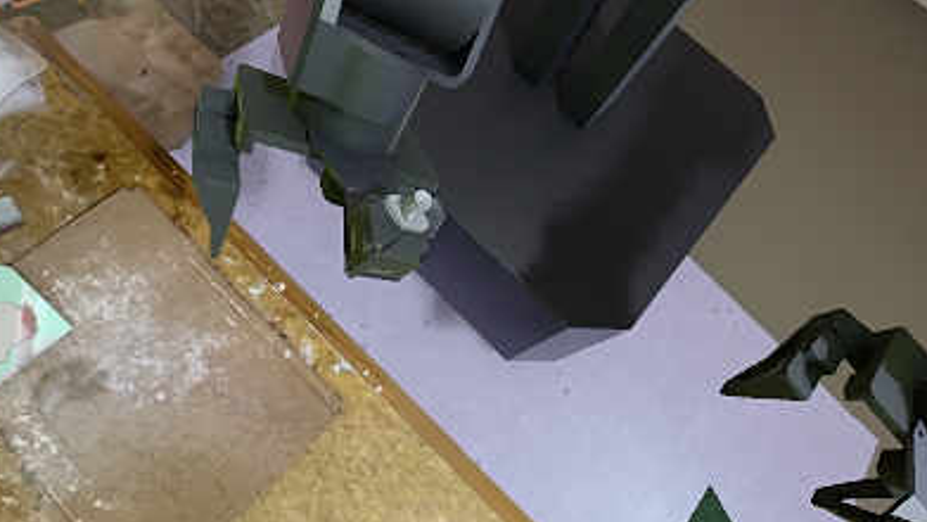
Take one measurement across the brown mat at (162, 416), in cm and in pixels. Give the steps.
Actual span ≈ 28.6 cm
Edges: (13, 259), (248, 507)
Span in the image = √((248 − 13)² + (507 − 259)²) = 342 px
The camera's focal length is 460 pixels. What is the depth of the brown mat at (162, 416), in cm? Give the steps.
Distance from the camera = focal length × actual span / span in the image = 460 × 28.6 / 342 = 38.5 cm
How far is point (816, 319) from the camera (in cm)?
29.1
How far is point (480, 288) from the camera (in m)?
0.662
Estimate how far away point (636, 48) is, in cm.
55.8
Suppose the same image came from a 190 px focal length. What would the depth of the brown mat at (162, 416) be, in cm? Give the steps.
Distance from the camera = focal length × actual span / span in the image = 190 × 28.6 / 342 = 15.9 cm
